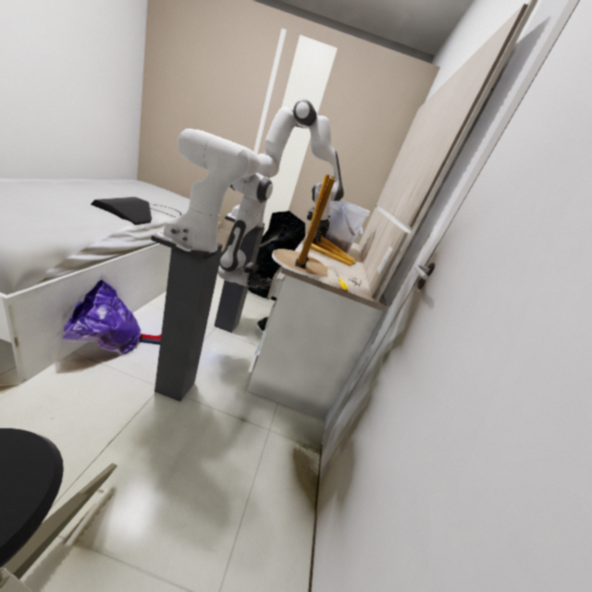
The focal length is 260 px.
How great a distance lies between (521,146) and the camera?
63.1cm

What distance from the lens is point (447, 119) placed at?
41.76 inches

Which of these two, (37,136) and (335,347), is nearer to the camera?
(335,347)

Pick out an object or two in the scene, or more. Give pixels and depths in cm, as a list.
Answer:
- partly assembled round table [283, 259]: 120.4 cm
- purple plastic bag [103, 320]: 129.5 cm
- flat black box [134, 208]: 171.5 cm
- yellow brown wooden leg [325, 199]: 101.1 cm

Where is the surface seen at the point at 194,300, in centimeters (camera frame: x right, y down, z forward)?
(-40.7, 1.7, 104.9)

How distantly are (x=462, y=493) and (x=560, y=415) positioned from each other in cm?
21.3

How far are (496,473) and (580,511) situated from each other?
11.3 cm

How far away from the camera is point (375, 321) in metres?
1.20

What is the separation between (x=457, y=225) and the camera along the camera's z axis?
2.617 feet

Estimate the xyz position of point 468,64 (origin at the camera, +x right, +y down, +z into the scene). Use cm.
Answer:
(69.8, -93.7, 105.4)

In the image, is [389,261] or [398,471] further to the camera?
[389,261]

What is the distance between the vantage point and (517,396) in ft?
1.33

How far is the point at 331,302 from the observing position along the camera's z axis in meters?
1.20

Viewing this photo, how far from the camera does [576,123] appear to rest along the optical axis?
19.32 inches

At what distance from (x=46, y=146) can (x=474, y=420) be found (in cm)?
277.7

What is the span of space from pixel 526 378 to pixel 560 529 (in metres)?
0.18

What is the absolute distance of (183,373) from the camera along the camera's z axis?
1217 mm

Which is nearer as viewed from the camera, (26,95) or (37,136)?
(26,95)
